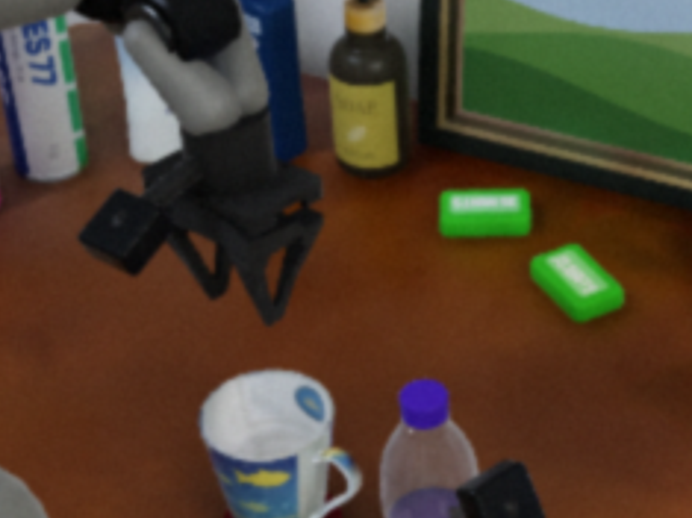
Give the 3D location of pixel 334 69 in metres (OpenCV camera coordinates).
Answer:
(-0.010, -0.168, 1.671)

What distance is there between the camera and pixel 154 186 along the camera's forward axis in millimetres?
1145

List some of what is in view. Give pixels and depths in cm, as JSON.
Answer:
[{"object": "white mug", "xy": [281, 495], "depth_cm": 130.3}]

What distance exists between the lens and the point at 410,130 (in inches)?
67.81

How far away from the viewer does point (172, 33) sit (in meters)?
1.127

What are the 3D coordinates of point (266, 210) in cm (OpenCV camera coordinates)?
(-4.8, -3.0, 115.0)

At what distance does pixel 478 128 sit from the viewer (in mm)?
1728

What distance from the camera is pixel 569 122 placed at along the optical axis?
1677mm

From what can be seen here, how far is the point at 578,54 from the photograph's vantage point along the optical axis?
5.387ft

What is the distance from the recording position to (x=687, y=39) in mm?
1583

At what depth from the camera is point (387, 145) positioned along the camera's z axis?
5.582ft
